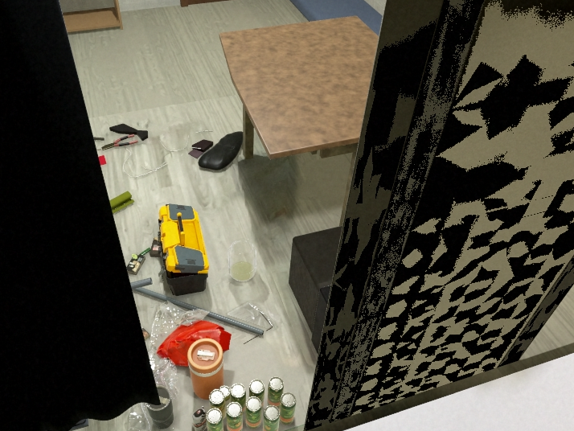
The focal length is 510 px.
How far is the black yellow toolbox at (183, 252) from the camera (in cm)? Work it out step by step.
Real size ≈ 39.4 cm
Edge pixels: (182, 205), (184, 294)
Apparent size = √((184 − 182)² + (294 − 205)²) = 89 px
Depth = focal length × real size / apparent size = 510 × 39.4 / 89 = 225.8 cm
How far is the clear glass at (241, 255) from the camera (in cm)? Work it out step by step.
Real size ≈ 19.0 cm
Edge pixels: (241, 238), (241, 281)
Apparent size = 281 − 238 = 43 px
Depth = focal length × real size / apparent size = 510 × 19.0 / 43 = 225.3 cm
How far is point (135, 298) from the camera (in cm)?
216.0
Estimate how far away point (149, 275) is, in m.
2.25
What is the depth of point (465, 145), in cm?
100.9
